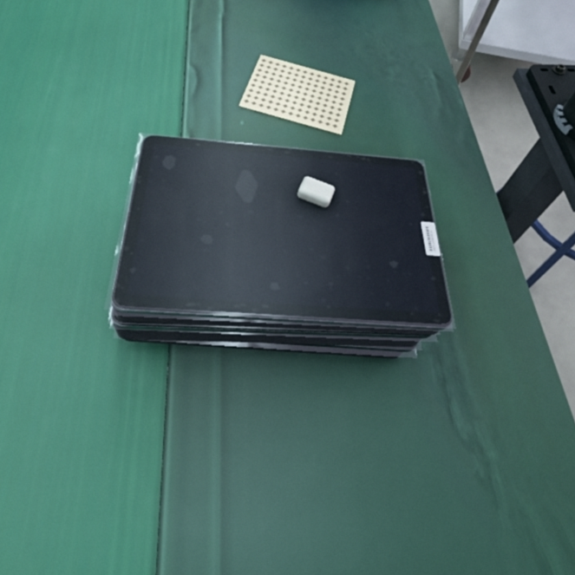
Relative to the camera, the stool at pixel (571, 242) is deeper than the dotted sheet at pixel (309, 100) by 61 cm.
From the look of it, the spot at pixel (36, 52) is 55 cm from the camera.
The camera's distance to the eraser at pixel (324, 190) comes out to 37 cm.
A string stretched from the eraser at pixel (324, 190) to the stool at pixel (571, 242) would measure 102 cm.
